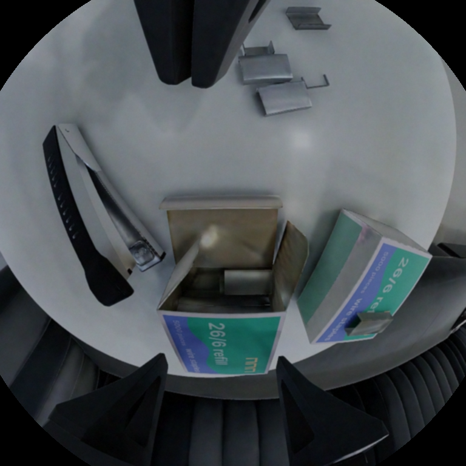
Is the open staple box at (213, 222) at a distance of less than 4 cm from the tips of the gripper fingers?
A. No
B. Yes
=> A
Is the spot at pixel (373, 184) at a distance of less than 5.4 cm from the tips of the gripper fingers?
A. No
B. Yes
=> A
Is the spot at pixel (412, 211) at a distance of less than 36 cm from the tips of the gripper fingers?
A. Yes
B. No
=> A
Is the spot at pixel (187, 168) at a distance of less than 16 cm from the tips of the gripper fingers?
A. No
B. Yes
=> B
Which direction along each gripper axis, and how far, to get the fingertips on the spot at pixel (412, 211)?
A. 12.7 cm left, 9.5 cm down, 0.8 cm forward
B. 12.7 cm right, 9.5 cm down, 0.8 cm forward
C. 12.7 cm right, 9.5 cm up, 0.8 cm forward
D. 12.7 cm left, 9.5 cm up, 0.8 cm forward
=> C
